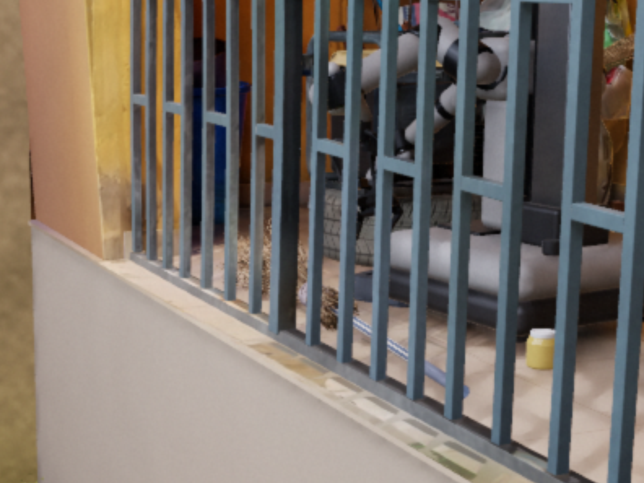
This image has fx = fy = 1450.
| the surface at (345, 376) camera range (feet) | 9.1 |
| the surface at (355, 319) camera range (feet) | 10.1 |
| the surface at (441, 420) camera range (feet) | 8.1 |
| the surface at (378, 448) camera range (feet) | 8.2 |
| the surface at (77, 244) camera range (feet) | 13.8 |
| the surface at (597, 430) camera range (feet) | 8.1 |
